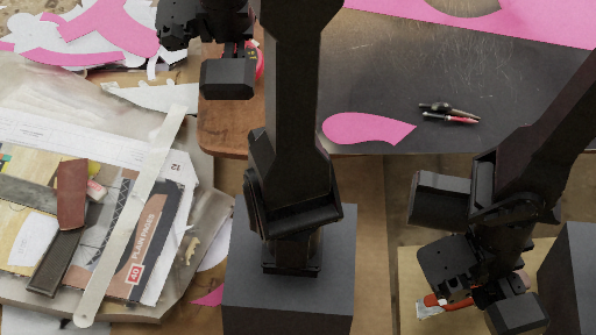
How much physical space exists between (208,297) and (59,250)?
0.623ft

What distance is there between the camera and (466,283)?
887 mm

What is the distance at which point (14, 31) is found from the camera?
131.0cm

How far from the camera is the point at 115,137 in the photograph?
3.741 ft

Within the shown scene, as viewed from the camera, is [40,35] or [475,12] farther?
[40,35]

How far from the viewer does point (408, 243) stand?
1130mm

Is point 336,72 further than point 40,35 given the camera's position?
No

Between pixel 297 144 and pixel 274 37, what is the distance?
14.4cm

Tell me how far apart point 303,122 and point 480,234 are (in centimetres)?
24.9

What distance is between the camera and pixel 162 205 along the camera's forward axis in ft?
3.541

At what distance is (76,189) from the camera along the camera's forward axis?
1.070 metres

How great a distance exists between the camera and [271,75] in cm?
70.8

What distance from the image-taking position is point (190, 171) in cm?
111.4

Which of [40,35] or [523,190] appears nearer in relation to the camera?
[523,190]

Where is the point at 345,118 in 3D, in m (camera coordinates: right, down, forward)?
(0.059, -0.062, 1.048)

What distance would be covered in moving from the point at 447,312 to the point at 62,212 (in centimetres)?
49.3

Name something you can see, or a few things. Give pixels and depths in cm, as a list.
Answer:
- paper slip (32, 239): 104.3 cm
- grey metal blade (29, 198): 107.4 cm
- white printed paper sheet (34, 125): 114.7 cm
- silver metal ruler (135, 208): 107.3 cm
- plastic bag (123, 116): 117.3 cm
- pink scrap (361, 122): 104.3 cm

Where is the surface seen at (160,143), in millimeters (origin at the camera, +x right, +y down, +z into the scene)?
(-185, -32, 1133)
